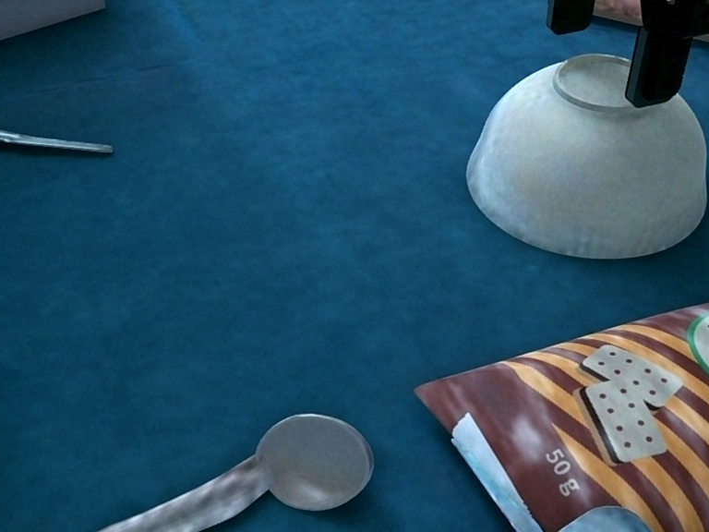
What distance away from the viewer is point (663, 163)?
0.470m

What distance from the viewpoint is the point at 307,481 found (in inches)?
15.02

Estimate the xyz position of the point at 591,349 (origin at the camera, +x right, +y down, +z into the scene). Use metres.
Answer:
(0.092, 0.032, 0.394)

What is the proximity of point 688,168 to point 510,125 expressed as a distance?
0.281 ft

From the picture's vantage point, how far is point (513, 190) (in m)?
0.489

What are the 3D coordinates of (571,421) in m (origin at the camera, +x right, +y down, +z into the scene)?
(0.078, 0.056, 0.367)

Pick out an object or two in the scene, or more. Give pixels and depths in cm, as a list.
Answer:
- bent spoon [301, 468]: 38.4 cm

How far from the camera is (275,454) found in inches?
15.19

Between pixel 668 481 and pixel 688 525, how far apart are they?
16 millimetres

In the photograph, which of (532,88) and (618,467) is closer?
(618,467)

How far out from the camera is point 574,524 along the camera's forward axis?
325 millimetres

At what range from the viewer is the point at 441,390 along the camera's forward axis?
392 millimetres

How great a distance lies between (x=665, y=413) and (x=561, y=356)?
0.045 m

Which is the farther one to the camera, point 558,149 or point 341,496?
point 558,149

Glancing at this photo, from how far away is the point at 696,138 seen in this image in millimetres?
487

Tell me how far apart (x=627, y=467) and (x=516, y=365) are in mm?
59

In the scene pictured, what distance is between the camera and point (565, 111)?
477mm

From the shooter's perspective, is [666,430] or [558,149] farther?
[558,149]
